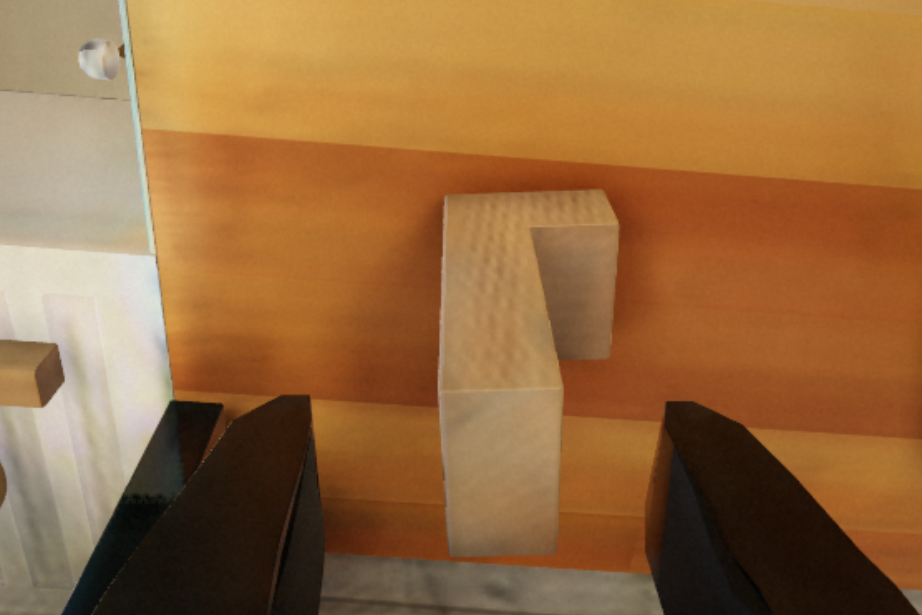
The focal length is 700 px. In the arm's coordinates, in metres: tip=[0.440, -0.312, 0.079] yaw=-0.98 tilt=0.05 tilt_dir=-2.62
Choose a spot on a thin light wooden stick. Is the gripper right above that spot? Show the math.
Thin light wooden stick: pixel (15, 370)
Where the gripper would land: (478, 303)
Gap right in the image ≈ -0.091 m
Gap up in the image ≈ -0.010 m
Image right, in the arm's axes = (cos(yaw), sin(yaw)) = (cos(-0.98), sin(-0.98)) = (0.557, -0.830)
Image up, in the arm's axes = (-sin(yaw), cos(yaw)) = (0.830, 0.557)
Move = gap right × image right + gap up × image up = -0.091 × (0.557, -0.830) + (-0.010) × (0.830, 0.557) = (-0.059, 0.070) m
Target = tip + move = (0.440, -0.312) + (-0.059, 0.070) = (0.381, -0.242) m
Length of the move = √((-0.059)² + 0.070²) = 0.092 m
Lined up (within 0.02 m)? 0.092 ≥ 0.02, so no
